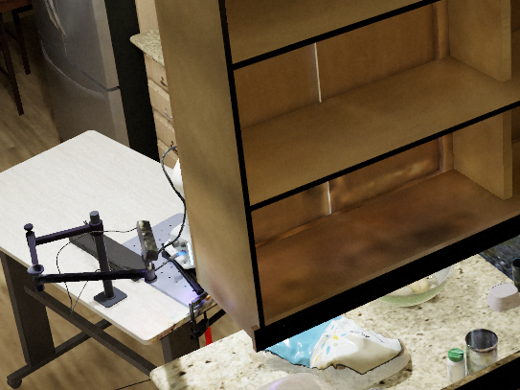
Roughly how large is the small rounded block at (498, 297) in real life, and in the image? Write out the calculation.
Physical size ~ 9.6 cm
Endpoints: (486, 302), (517, 292)
Apparent size = sqrt((517 - 486)**2 + (302 - 292)**2) = 33 px
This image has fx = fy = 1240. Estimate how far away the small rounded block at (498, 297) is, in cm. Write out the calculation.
Distance = focal length * physical size / apparent size = 1240 * 9.6 / 33 = 360.7 cm
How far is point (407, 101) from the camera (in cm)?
285.1
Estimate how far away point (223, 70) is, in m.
2.380
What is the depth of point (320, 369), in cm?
326.3
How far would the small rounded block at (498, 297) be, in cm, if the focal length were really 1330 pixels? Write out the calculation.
Distance = focal length * physical size / apparent size = 1330 * 9.6 / 33 = 386.9 cm
